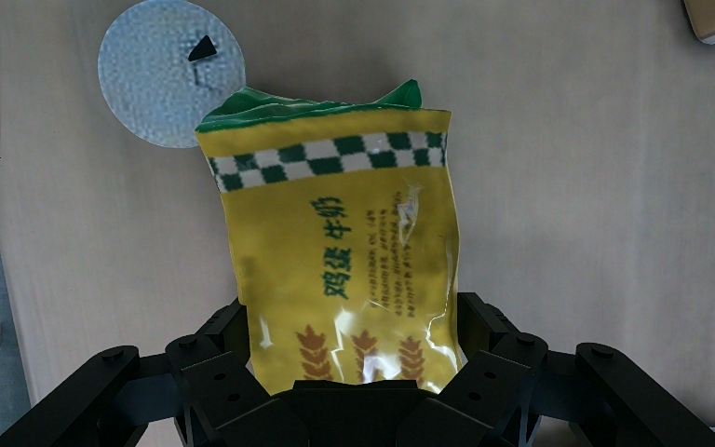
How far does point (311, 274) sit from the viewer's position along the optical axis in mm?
124

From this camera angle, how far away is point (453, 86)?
18.6 centimetres

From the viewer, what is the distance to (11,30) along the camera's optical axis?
16.7cm

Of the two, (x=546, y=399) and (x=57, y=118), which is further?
(x=57, y=118)

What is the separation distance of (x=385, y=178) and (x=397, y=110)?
23 mm

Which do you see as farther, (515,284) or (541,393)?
(515,284)

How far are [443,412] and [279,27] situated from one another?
188 millimetres

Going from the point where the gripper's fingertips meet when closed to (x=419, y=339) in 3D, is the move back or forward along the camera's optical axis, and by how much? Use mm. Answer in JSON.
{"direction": "back", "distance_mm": 19}

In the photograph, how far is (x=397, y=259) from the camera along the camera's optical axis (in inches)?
4.83

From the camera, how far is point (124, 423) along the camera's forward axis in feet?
0.30

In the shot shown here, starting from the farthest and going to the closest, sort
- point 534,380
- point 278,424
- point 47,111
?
1. point 47,111
2. point 534,380
3. point 278,424

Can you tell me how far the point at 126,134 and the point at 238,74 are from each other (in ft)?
0.22

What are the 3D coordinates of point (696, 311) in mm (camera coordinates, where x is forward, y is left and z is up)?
(214, -218, -57)

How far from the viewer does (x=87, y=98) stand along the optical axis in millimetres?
174

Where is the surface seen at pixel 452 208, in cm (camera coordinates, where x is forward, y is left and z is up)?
(11.9, -3.4, 0.6)

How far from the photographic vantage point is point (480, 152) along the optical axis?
19.1cm

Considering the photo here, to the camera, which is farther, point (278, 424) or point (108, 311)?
point (108, 311)

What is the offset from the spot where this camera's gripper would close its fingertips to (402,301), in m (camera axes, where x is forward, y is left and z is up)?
(-0.025, -0.017, 0.009)

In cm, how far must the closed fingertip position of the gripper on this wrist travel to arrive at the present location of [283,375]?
4.1

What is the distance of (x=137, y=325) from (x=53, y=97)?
0.13 meters

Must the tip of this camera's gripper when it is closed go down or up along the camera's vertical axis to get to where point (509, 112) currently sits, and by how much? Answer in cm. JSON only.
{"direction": "up", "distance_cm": 10.2}

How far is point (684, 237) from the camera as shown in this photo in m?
0.21

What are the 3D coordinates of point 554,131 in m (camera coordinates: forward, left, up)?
(0.193, -0.114, 0.053)

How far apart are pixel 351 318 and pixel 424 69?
5.49 inches

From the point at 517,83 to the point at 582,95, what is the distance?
4.0 cm

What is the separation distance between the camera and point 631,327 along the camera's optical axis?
0.21 m

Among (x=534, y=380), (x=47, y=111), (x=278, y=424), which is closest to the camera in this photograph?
(x=278, y=424)
